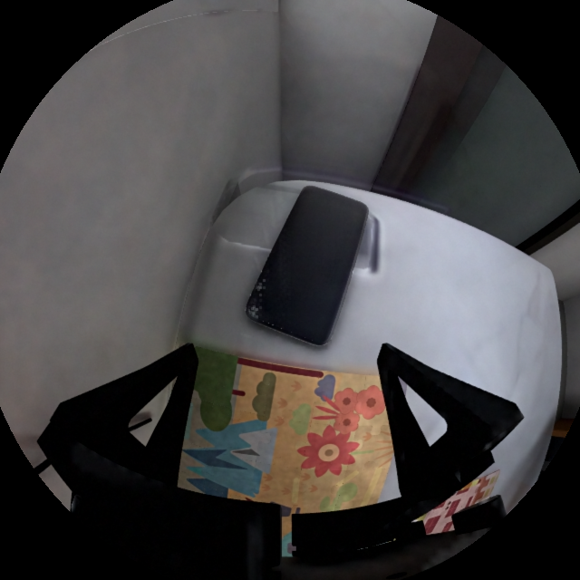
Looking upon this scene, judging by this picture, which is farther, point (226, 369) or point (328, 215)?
point (328, 215)

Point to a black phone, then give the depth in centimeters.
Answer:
(293,301), 19.6 centimeters

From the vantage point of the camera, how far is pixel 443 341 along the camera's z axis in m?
0.20

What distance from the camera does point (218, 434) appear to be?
0.542ft

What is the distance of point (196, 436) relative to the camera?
0.16 m

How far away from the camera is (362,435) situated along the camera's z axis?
0.543 ft

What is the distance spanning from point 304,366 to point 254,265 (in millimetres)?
111

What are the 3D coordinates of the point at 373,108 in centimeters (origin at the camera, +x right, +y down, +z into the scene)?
(21.9, -47.5, 39.1)

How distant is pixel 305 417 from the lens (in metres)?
0.17

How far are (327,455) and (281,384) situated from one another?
0.09 m

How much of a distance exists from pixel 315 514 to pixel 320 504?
0.17 metres

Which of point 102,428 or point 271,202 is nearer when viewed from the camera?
point 102,428

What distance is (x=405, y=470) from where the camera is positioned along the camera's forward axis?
0.06 m

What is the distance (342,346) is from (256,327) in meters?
0.08

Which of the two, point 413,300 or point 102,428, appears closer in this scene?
point 102,428

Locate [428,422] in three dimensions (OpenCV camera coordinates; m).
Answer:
(0.149, 0.144, 0.168)

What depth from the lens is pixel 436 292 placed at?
212mm

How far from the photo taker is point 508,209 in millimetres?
531
